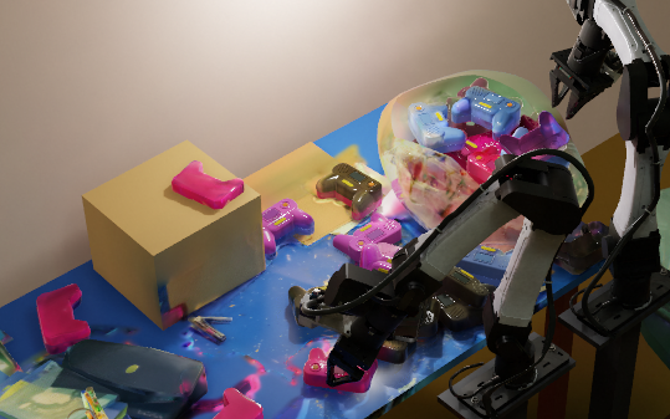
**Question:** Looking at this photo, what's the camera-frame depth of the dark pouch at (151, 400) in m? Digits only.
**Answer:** 2.51

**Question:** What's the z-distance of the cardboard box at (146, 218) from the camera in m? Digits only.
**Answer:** 2.62

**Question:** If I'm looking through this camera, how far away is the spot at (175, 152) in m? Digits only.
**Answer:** 2.76

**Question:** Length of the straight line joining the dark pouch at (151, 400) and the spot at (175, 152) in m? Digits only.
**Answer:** 0.48

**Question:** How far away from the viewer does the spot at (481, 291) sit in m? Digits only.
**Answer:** 2.65

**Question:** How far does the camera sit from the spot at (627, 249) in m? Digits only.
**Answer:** 2.59

